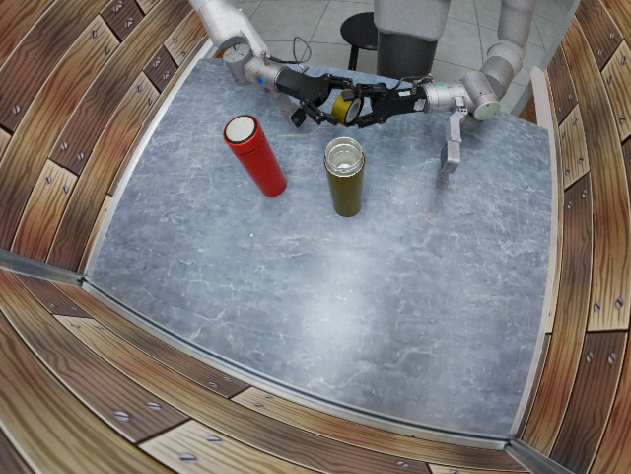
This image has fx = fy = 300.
**What's the straight distance from the olive-yellow thermos lid at x=350, y=109 over to the red thermos lid at x=244, y=133?
(A) 183 millimetres
(B) 119 millimetres**
A

**What depth would a depth sensor at the camera report for the red thermos lid at x=244, y=133?
(A) 464 millimetres
(B) 226 millimetres**
A

**What's the z-distance of the red thermos bottle at x=267, y=171 from the camera?
(A) 566 millimetres
(B) 324 millimetres**
A

**Pick the nearer of the olive-yellow thermos lid at x=350, y=109 and pixel x=390, y=67.
(A) the olive-yellow thermos lid at x=350, y=109
(B) pixel x=390, y=67**
A

**Can you tell how far pixel x=263, y=159 is from the camera?
(A) 273 millimetres
(B) 527 millimetres
(C) 142 millimetres
(D) 73 millimetres**
B

**Give the depth of pixel x=425, y=6 relative to the camera.
(A) 251 millimetres
(B) 998 millimetres
(C) 501 millimetres**
C

**Estimate the distance from the camera to pixel x=213, y=19.
(A) 342 millimetres
(B) 483 millimetres**
B

**Identify whichever of pixel x=259, y=161 and pixel x=269, y=187 lies farther from the camera.
(A) pixel x=259, y=161
(B) pixel x=269, y=187**
B

